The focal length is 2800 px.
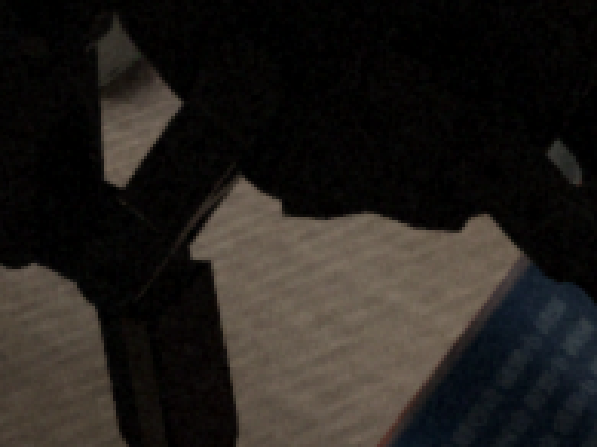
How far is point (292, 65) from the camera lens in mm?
432

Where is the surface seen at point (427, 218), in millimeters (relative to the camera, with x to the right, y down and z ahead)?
(20, -1, 441)

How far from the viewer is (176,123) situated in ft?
1.457

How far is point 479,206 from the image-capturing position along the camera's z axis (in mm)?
436

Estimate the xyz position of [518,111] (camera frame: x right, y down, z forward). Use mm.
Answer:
(33, -17, 423)

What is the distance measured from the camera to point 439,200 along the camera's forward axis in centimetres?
43.7

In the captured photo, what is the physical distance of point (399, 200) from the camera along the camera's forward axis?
0.440 meters

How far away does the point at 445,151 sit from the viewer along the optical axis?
16.71 inches

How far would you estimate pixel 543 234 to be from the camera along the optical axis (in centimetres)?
42.4

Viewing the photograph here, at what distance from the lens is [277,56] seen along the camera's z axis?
1.407 feet

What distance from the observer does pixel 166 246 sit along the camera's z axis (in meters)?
0.463
